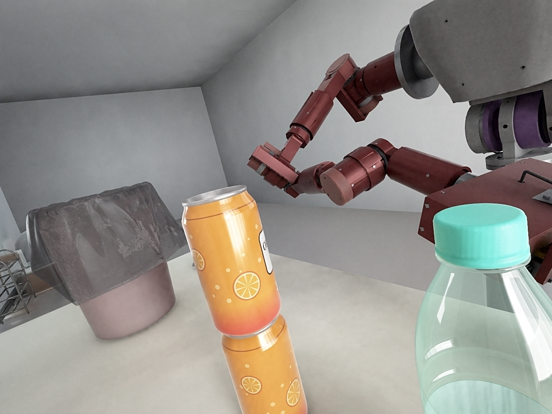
- Q: distance between the spot at x=241, y=343 and the container @ x=90, y=251, in m? Answer in JSON.
- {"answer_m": 0.343}
- Estimate the distance from the camera to the container @ x=90, y=251. (in m) Answer in JSON.
- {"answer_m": 0.453}
- Going by depth from the camera, is the spot at x=493, y=146 the nearer one relative to the spot at x=79, y=348? Answer in JSON.
- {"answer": false}
- I'd like the distance from the camera to the spot at x=405, y=409. (in m) Answer in JSON.
- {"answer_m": 0.270}
- How much distance separates the camera from the spot at x=241, y=343, in m? Answer in JSON.
- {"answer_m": 0.242}
- How far back from the lens is the spot at x=170, y=402, in m? Answer in JSON.
- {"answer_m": 0.345}
